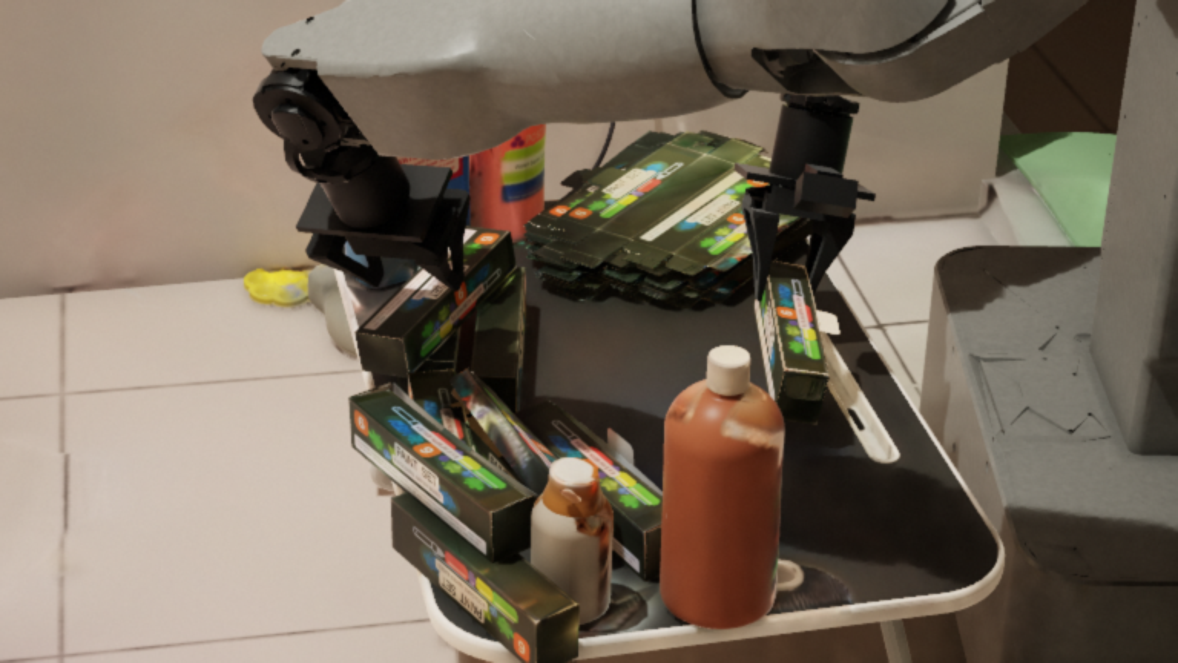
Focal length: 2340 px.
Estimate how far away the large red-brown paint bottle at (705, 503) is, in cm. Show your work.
Real size ~ 7.6 cm
Edge pixels: (662, 502), (780, 506)
Size in pixels = sqrt((780 - 662)**2 + (506 - 502)**2) = 118 px
Distance from the camera = focal length * real size / size in pixels = 2340 * 7.6 / 118 = 150.7 cm
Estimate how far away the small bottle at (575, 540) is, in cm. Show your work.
Real size ~ 5.3 cm
Edge pixels: (530, 540), (612, 540)
Size in pixels = 612 - 530 = 82 px
Distance from the camera = focal length * real size / size in pixels = 2340 * 5.3 / 82 = 151.2 cm
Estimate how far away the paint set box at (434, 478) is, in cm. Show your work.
Real size ~ 5.1 cm
Edge pixels: (416, 500), (464, 442)
Size in pixels = sqrt((464 - 416)**2 + (500 - 442)**2) = 75 px
Distance from the camera = focal length * real size / size in pixels = 2340 * 5.1 / 75 = 159.1 cm
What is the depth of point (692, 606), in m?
1.538
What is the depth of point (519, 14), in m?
1.467
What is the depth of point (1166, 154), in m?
1.674
